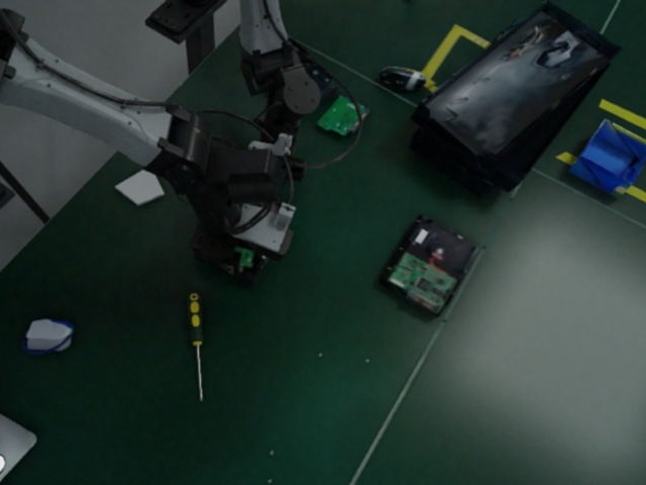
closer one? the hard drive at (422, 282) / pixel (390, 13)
hard drive at (422, 282)
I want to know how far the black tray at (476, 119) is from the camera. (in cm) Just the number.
115.8
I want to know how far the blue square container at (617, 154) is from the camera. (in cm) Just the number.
124.8
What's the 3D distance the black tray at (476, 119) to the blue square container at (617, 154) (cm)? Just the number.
28.7
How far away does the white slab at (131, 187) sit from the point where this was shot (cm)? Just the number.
110.7
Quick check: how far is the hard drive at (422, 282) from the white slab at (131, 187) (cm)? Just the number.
48.8
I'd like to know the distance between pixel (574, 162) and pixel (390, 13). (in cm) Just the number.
46.1
